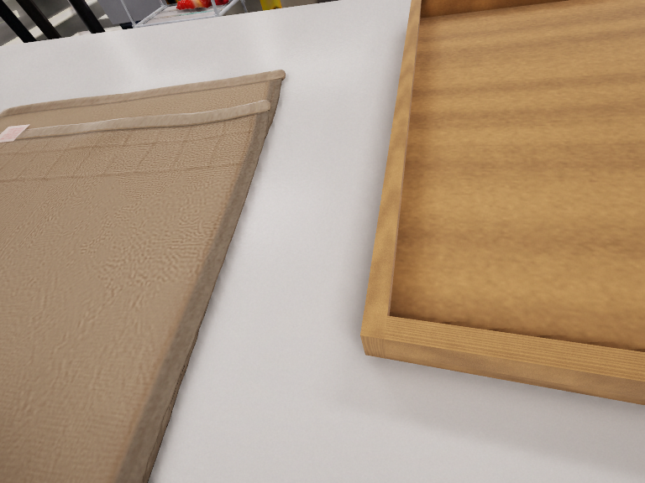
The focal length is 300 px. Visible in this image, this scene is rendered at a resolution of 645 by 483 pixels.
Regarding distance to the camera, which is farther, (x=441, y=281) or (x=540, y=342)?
(x=441, y=281)

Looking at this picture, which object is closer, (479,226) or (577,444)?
(577,444)

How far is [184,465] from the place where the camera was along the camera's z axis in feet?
0.359

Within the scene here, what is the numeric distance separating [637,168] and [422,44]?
0.565ft

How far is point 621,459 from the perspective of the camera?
8.9 centimetres

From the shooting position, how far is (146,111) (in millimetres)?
270

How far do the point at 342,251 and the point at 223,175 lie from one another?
99 mm

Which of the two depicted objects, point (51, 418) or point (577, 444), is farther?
point (51, 418)

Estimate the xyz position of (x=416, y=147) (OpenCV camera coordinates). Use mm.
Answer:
(54, -54, 171)

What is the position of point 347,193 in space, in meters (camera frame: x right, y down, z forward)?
(0.014, -0.028, 0.172)

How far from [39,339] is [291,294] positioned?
0.127m

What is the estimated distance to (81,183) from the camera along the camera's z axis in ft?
0.725

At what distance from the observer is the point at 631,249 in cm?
11.6

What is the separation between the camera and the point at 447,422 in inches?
4.03

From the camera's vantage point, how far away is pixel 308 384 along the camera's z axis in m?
0.117

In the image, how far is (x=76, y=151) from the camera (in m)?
0.247

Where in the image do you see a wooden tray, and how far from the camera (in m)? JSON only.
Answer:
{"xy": [617, 362], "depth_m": 0.082}

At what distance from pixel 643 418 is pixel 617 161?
11.1cm
